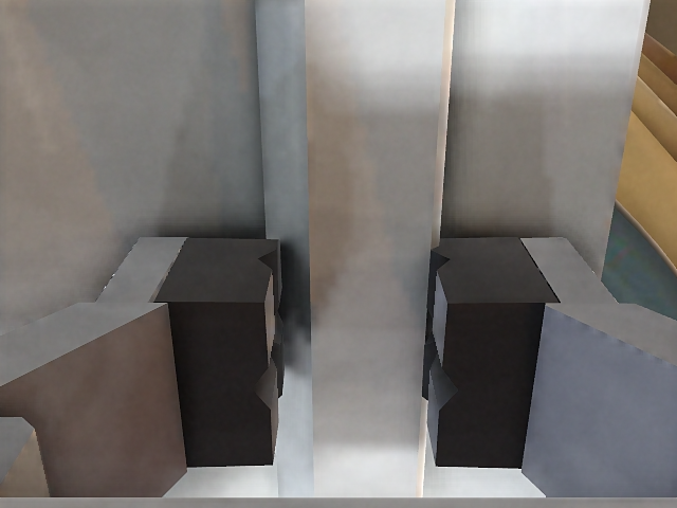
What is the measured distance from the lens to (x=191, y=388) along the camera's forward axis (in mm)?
61

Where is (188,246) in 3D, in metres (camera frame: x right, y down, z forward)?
(-0.015, -0.001, 0.068)

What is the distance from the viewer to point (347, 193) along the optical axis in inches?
2.55

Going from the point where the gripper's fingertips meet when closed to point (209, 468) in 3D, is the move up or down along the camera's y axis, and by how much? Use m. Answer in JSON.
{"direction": "down", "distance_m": 0.023}

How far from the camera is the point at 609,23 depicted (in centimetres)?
6.5

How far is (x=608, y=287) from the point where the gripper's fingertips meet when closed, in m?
0.13

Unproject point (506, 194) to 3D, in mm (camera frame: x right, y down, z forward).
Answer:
(18, -6, 72)

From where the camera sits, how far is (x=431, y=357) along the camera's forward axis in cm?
7.1

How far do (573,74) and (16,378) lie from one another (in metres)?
0.06

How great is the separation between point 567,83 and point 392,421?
0.132ft

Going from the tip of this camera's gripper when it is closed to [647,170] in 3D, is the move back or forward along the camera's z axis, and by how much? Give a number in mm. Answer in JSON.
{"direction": "forward", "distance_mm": 117}

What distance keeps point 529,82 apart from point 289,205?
2.7cm

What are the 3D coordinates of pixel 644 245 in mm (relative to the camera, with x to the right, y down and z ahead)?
(81, -2, 180)

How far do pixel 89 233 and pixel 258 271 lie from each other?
0.02 m

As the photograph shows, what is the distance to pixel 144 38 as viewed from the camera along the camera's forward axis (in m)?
0.07

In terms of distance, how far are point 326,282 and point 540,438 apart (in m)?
0.03

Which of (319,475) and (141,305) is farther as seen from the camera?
(319,475)

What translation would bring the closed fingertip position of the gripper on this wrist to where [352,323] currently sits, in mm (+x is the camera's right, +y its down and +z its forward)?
(0, 3, -7)

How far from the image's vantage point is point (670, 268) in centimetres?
18.3

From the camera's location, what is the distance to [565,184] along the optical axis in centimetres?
7.2

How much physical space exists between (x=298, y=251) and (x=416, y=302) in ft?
0.04

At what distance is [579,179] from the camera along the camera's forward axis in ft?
0.23

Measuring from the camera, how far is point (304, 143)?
0.207 feet
